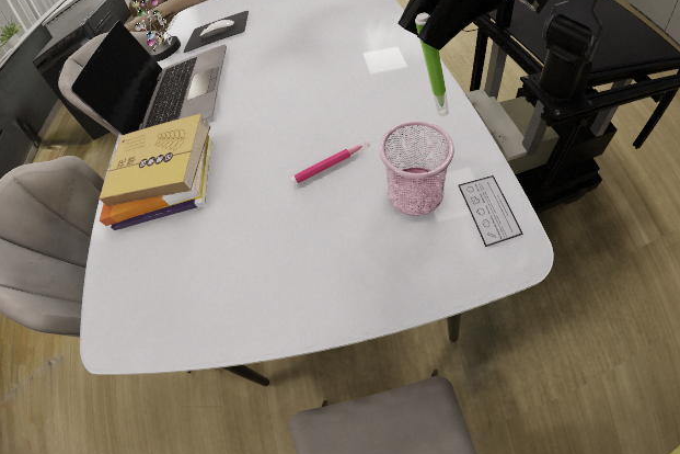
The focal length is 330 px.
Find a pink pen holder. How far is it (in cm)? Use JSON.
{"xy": [419, 174], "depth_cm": 35.6}
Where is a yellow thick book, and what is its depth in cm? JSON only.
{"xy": [175, 167], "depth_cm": 44.5}
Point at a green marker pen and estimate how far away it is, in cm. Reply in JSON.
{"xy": [433, 68], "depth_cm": 29.1}
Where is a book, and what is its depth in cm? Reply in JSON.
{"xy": [191, 205], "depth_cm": 46.4}
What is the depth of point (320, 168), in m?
0.480
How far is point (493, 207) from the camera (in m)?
0.437
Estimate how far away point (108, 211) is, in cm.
44.2
